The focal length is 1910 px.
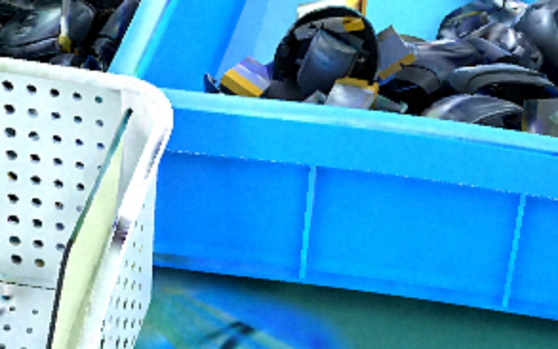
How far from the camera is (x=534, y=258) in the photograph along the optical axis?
36.93 inches

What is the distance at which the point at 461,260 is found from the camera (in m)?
0.948

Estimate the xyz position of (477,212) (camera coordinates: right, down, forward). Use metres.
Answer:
(0.096, 0.019, 0.927)

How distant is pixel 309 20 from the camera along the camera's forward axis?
3.076 ft

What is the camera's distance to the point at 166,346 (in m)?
0.954

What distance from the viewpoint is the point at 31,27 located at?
1.080 metres

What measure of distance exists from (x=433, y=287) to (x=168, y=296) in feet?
0.443

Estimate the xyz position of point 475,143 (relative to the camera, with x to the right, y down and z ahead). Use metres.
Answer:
(0.091, -0.014, 0.884)

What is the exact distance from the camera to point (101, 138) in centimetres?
91.3

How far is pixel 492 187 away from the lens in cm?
89.7

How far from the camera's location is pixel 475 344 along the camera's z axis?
95.8 centimetres

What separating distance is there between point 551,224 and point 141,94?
208 millimetres

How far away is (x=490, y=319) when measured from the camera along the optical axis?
3.185ft

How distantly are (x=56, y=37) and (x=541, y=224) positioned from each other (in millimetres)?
313

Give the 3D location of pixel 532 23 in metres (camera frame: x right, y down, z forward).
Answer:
(0.138, -0.082, 1.036)
